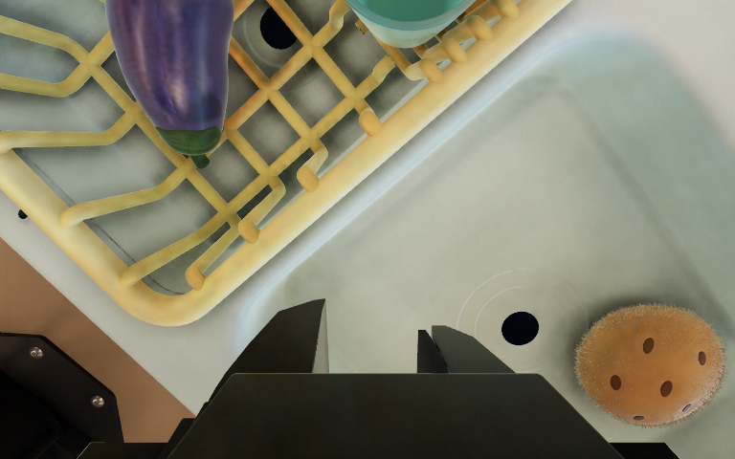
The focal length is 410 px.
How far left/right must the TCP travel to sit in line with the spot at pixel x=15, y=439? Left: 211mm.
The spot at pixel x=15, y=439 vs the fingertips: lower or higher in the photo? Lower.
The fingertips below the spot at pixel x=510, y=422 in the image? No.
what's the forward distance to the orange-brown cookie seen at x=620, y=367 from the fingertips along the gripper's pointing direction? 51mm.
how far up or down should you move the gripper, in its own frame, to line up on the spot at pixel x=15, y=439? Down: 126mm.
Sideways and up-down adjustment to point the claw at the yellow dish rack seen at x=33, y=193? Left: 104mm, up: 38mm.
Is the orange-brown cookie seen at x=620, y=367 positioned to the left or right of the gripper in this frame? Right.
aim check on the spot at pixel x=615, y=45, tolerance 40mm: No.
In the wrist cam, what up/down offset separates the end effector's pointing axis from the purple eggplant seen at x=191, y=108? Up: 63mm.
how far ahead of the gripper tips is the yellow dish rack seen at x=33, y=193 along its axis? 27mm.
